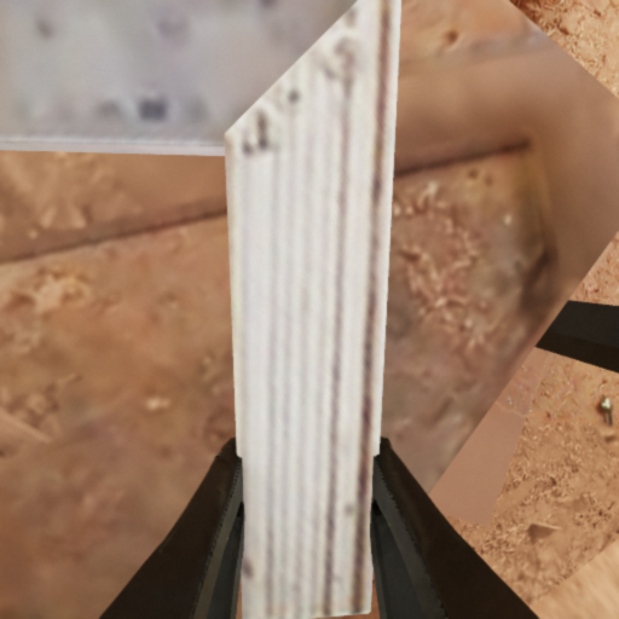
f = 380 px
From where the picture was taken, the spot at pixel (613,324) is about 34.3 centimetres away.
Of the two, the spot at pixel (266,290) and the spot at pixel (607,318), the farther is the spot at pixel (607,318).
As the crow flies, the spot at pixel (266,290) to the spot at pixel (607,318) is 39.4 centimetres.
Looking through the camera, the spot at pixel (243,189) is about 8.0 centimetres away.
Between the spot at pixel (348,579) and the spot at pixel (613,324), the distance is 36.8 centimetres.
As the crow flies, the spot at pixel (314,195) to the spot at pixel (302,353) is 3.5 centimetres.
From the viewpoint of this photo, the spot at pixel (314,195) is 8.1 centimetres away.
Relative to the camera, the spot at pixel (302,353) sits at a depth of 8.5 centimetres.
